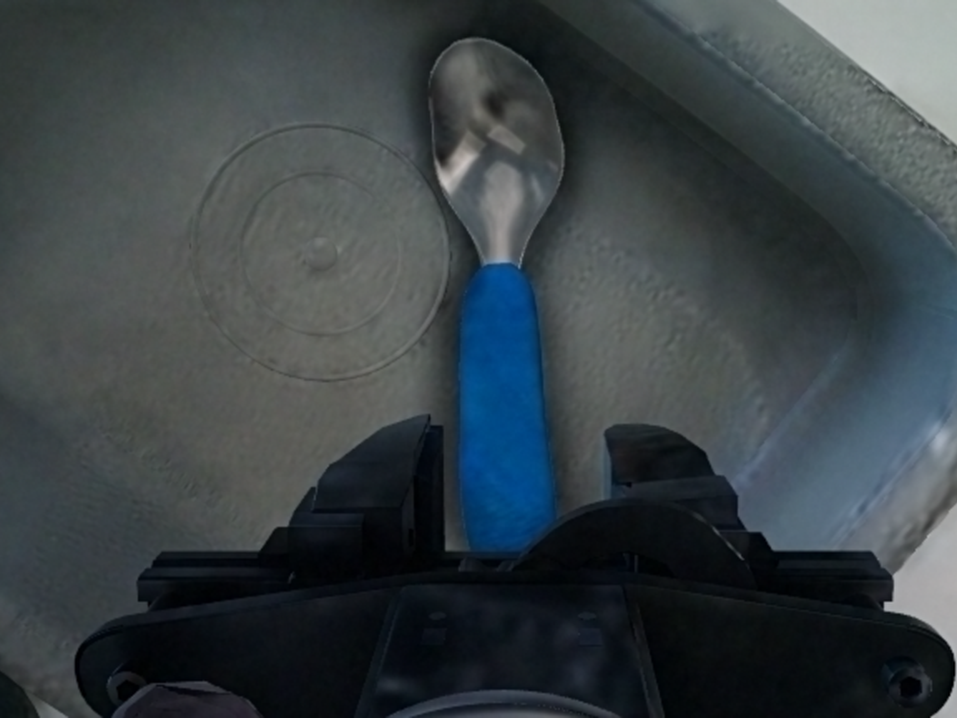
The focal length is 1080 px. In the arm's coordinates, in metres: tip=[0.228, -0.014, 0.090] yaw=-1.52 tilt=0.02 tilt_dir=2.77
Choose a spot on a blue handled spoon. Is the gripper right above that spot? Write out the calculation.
Blue handled spoon: at (489, 125)
Going straight down, the gripper lands at: (525, 413)
Gap right in the picture ≈ -0.009 m
Gap up in the picture ≈ 0.065 m
Picture right, in the arm's axes = (cos(yaw), sin(yaw)) = (cos(-1.52), sin(-1.52)) = (0.051, -0.999)
Picture up, in the arm's axes = (-sin(yaw), cos(yaw)) = (0.999, 0.051)
Move = gap right * picture right + gap up * picture up = -0.009 * (0.051, -0.999) + 0.065 * (0.999, 0.051) = (0.064, 0.012) m
New position = tip + move = (0.228, -0.014) + (0.064, 0.012) = (0.292, -0.002) m
Distance to move = sqrt(0.064^2 + 0.012^2) = 0.065 m
Lined up (within 0.02 m)? 0.065 >= 0.02, so no
